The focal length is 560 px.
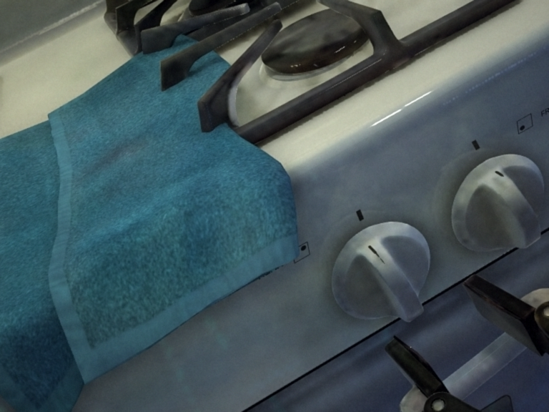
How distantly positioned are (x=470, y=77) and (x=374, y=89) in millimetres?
53

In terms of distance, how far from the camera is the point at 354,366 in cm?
34.3

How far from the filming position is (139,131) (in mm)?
362

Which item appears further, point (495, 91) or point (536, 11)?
point (536, 11)

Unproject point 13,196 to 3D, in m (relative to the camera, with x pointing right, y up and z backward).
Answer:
(-0.175, 0.006, -0.374)

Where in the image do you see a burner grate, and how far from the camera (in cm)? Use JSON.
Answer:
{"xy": [433, 33], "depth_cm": 32.7}

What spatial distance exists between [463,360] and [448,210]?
129mm

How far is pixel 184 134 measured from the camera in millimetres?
323

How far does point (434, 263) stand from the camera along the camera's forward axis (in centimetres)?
31.7

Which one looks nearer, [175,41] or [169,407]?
[169,407]

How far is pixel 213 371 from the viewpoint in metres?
0.299

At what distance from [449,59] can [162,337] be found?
215mm

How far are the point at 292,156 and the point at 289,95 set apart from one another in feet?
0.350

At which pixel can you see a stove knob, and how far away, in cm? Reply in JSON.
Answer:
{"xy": [392, 263], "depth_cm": 27.5}

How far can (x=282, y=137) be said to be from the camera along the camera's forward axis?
31.5cm

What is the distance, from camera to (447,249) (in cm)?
31.7

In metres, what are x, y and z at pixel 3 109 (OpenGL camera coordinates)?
(-0.266, 0.095, -0.547)

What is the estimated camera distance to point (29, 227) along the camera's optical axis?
0.325 m

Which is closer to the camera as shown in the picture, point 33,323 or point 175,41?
point 33,323
